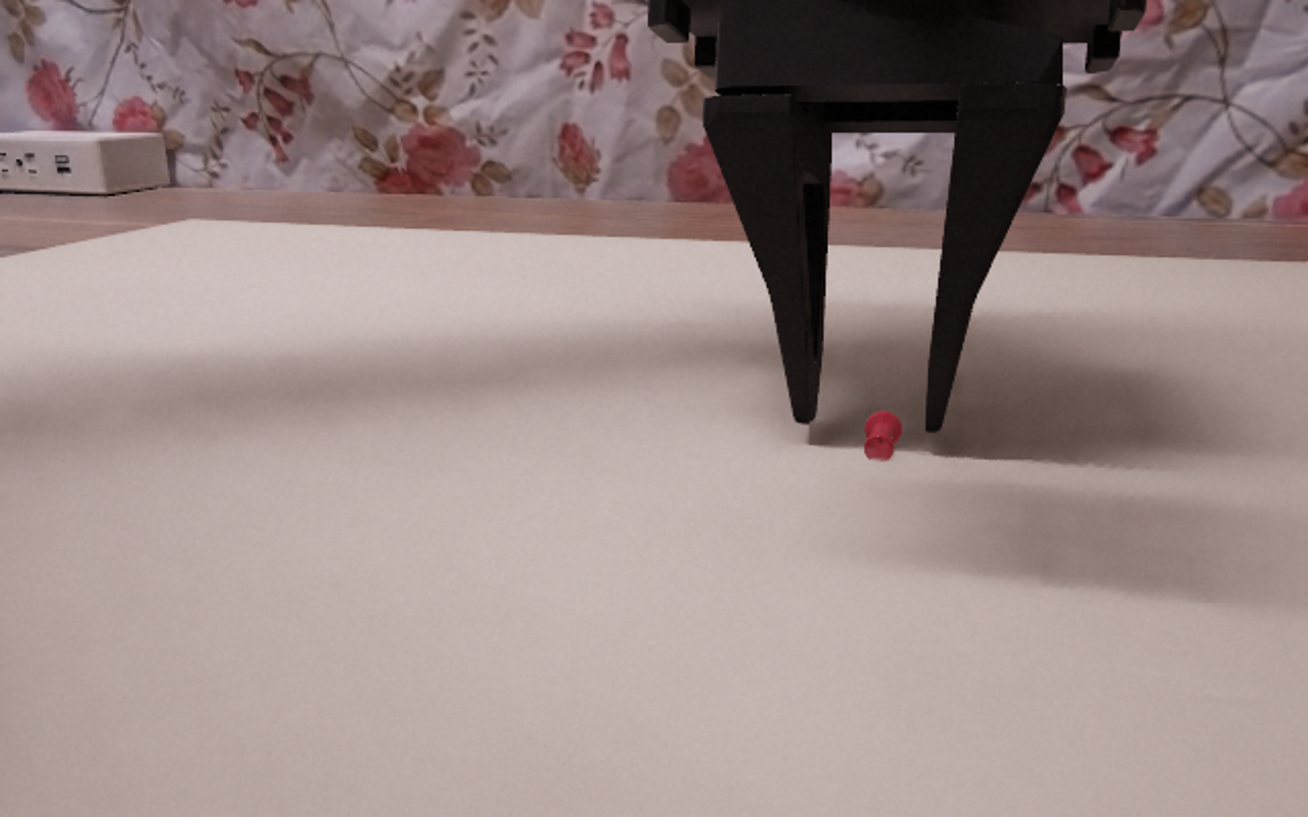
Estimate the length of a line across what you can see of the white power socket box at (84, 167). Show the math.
Actual span ≈ 5.5 cm
Edges: (84, 130), (84, 195)
Span in the image = 195 − 130 = 65 px
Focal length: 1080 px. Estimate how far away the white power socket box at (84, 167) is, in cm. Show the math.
Distance = focal length × actual span / span in the image = 1080 × 5.5 / 65 = 91.4 cm
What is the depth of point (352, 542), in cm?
21.6
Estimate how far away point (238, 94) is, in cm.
85.6
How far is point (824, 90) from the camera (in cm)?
23.0
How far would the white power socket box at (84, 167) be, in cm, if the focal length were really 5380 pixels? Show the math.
Distance = focal length × actual span / span in the image = 5380 × 5.5 / 65 = 455.2 cm
